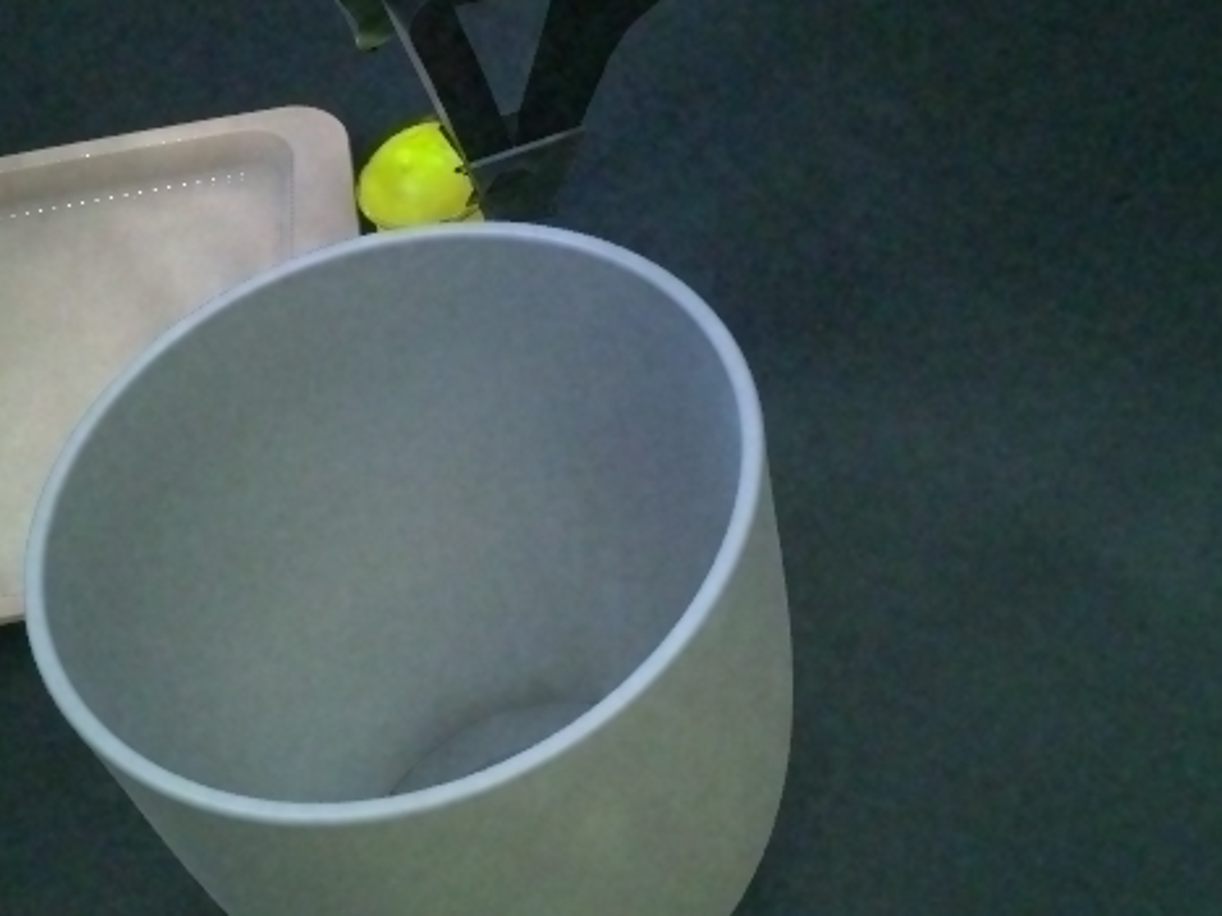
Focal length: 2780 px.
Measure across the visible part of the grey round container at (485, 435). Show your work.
True size ≈ 12.5 cm
Edges: (24, 569), (782, 569)
Size in the image = 782 - 24 = 758 px
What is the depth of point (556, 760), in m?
0.41
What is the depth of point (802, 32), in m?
0.67
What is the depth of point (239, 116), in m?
0.68
